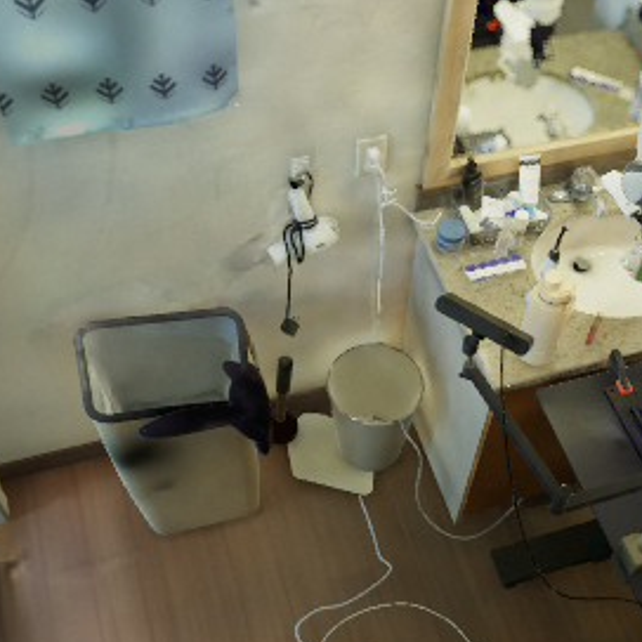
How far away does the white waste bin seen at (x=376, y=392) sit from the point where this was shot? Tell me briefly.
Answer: It's roughly 2.91 m from the lens.
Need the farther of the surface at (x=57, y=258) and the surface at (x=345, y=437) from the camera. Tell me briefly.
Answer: The surface at (x=345, y=437) is more distant.
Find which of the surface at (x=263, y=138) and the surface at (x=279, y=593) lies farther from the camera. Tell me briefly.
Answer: The surface at (x=279, y=593), I'd say.
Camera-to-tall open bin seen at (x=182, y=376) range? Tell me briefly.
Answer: 2.64 m.
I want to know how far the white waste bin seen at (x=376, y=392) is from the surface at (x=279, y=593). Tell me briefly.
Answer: Looks like 0.67 m.
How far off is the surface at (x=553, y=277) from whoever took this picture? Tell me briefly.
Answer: 1.95 m from the camera.
